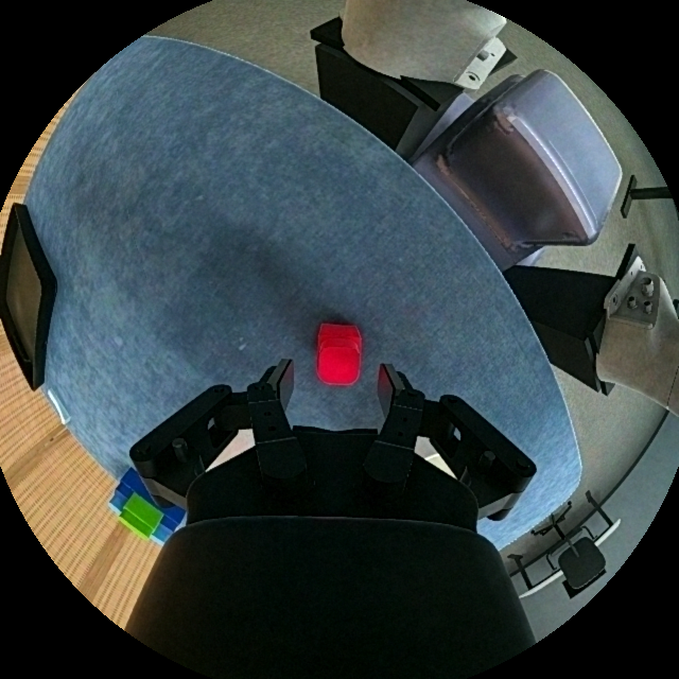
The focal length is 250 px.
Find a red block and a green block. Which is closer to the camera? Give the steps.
Red block: at (346, 352), depth ~ 16.9 cm
Green block: at (135, 516), depth ~ 22.9 cm
Compare the depths: 16.9 < 22.9
Answer: red block
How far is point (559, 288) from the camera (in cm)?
32.5
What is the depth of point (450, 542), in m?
0.023
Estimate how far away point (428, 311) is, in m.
0.218
